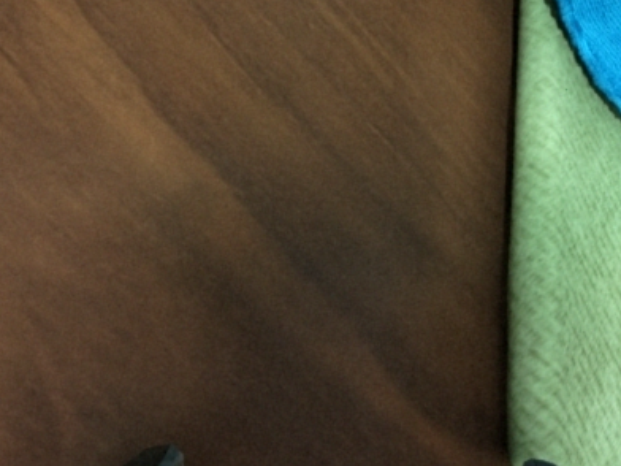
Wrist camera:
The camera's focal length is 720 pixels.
Camera distance of the spot at pixel (x=579, y=411)?
19.0 cm

Camera distance of the spot at pixel (x=285, y=273)?
17.3 cm

Camera distance of the spot at pixel (x=609, y=305)?
20.9 cm

Camera distance of the spot at pixel (x=561, y=400)?
18.5 cm

Camera distance of the spot at pixel (x=57, y=208)?
14.7 cm

